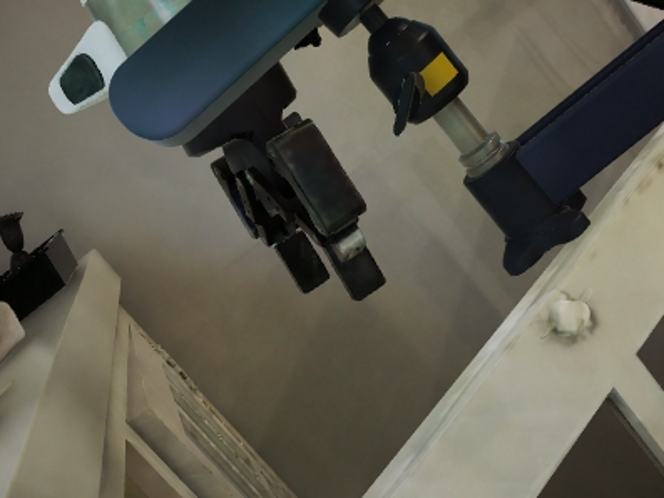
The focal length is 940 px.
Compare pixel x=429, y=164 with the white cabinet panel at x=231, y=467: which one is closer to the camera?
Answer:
The white cabinet panel at x=231, y=467
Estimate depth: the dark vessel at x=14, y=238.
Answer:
3.7 feet
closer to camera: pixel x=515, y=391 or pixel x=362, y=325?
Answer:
Pixel x=515, y=391
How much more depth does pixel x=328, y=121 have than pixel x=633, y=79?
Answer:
3.5 feet
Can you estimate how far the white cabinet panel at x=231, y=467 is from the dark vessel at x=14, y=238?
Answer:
1.2 feet
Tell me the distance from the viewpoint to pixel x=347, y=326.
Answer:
4.7 feet
